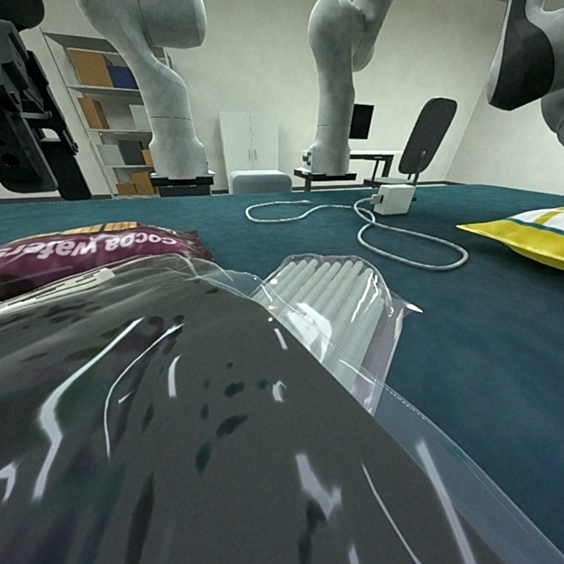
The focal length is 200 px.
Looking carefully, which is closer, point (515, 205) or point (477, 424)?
point (477, 424)

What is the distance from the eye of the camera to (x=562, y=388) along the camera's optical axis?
94 mm

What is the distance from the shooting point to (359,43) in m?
0.532

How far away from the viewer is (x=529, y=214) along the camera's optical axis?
201 millimetres

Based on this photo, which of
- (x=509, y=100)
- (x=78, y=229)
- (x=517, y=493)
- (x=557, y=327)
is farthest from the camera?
(x=509, y=100)

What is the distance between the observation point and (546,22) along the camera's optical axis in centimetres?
26.8

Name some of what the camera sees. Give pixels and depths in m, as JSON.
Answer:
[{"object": "yellow marshmallow bag", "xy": [529, 240], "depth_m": 0.187}, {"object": "white usb cable", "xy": [363, 217], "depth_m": 0.292}, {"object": "white charger brick", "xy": [395, 195], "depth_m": 0.321}]

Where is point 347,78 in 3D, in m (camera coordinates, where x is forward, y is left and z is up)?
(0.555, -0.186, 0.573)

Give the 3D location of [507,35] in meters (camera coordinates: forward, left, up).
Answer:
(0.297, -0.341, 0.372)

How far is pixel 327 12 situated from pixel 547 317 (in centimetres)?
73.5

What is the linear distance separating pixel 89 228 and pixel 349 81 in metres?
0.747

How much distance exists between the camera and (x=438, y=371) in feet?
0.330

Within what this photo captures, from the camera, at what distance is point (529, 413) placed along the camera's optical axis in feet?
0.279

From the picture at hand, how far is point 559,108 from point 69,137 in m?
0.687

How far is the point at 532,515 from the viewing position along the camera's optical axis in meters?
0.061

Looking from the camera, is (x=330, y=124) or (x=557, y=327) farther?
(x=330, y=124)

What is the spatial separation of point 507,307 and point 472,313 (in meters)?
0.032

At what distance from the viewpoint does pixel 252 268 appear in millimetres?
185
